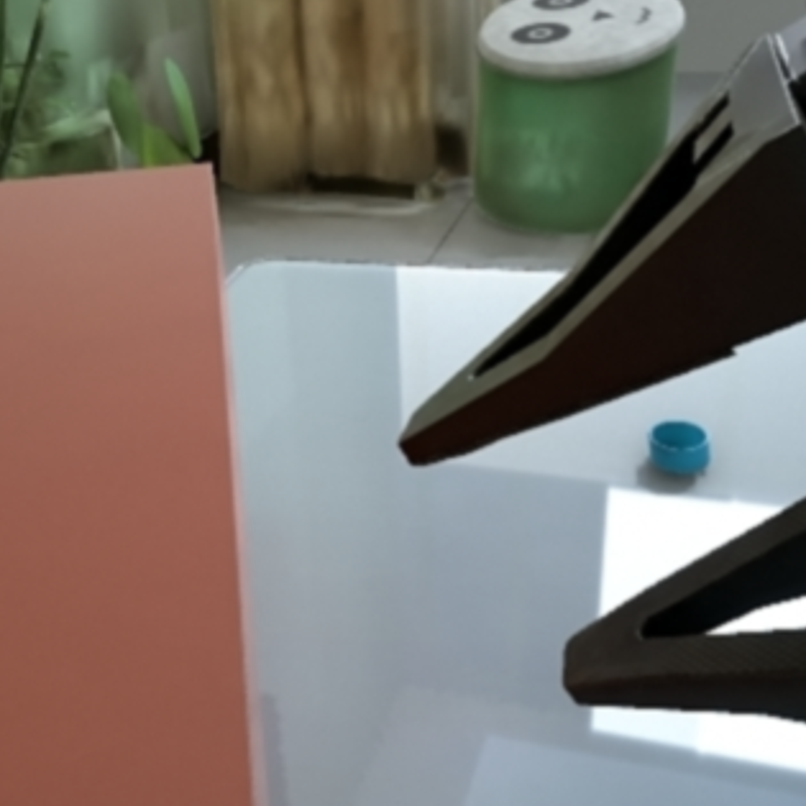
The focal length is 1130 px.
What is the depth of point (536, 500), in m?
0.377
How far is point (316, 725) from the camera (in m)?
0.290
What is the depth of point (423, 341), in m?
0.492
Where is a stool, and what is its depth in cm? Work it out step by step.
Position in the image: (561, 65)
Edge pixels: (476, 104), (670, 109)
Size in the image = √((670 - 476)² + (109 - 104)²) = 194 px
Actual size ≈ 30.9 cm
Depth = focal length · actual size / size in the image = 1130 · 30.9 / 194 = 180.0 cm
